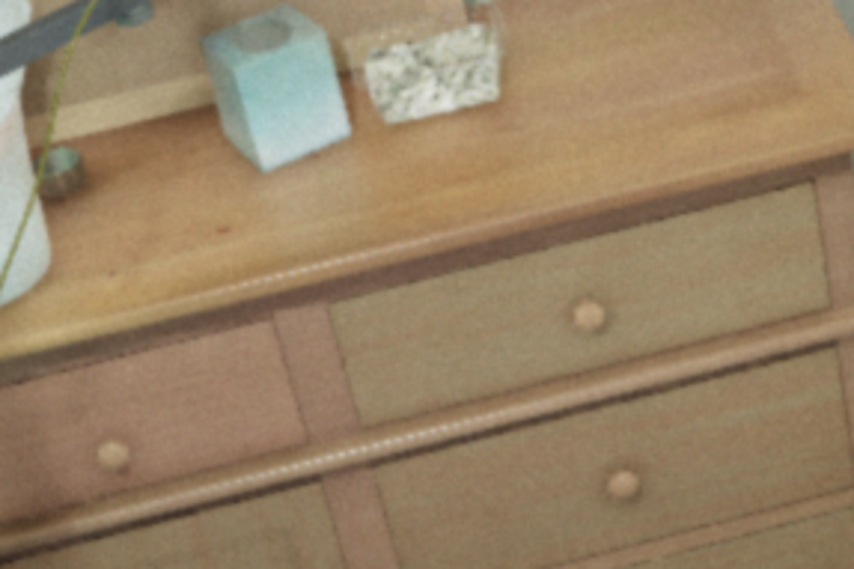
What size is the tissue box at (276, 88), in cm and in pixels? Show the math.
Actual size ≈ 17.1 cm
Opposite edges: (249, 18), (303, 154)
Apparent size = √((303 - 249)² + (154 - 18)²) = 146 px
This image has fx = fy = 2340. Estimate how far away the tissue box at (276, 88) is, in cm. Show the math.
Distance from the camera = focal length × actual size / apparent size = 2340 × 17.1 / 146 = 274.1 cm
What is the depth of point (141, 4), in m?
2.049
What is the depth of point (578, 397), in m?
2.630
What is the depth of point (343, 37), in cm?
274.8
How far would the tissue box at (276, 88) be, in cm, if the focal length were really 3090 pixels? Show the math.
Distance from the camera = focal length × actual size / apparent size = 3090 × 17.1 / 146 = 361.9 cm
